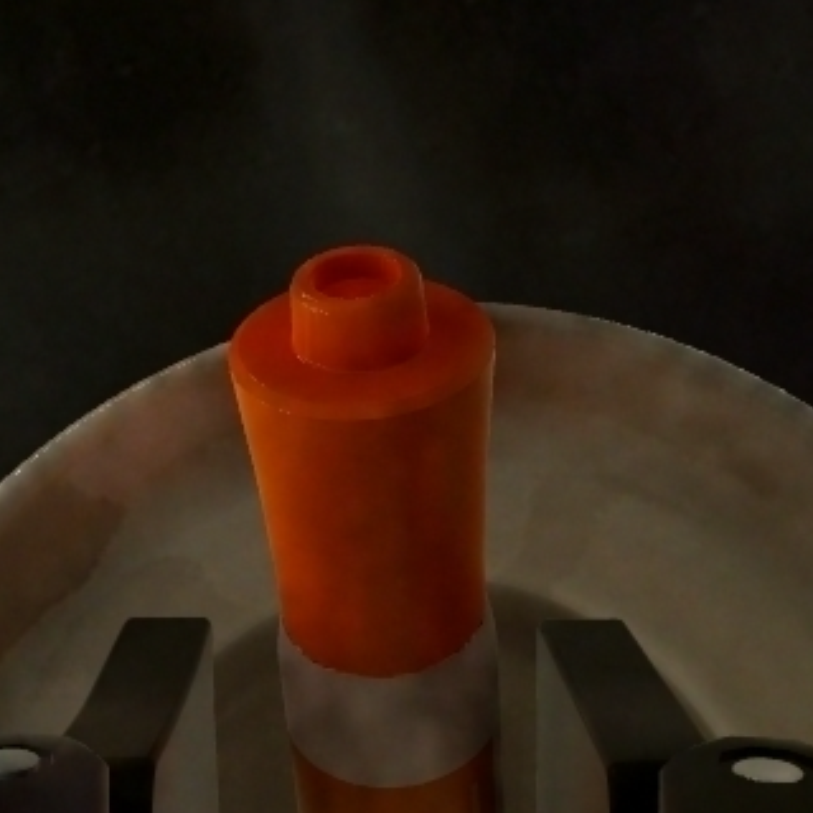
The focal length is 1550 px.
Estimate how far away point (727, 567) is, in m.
0.137
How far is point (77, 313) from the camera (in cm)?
21.5
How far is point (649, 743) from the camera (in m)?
0.099
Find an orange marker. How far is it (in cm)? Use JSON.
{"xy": [354, 750], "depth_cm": 11.4}
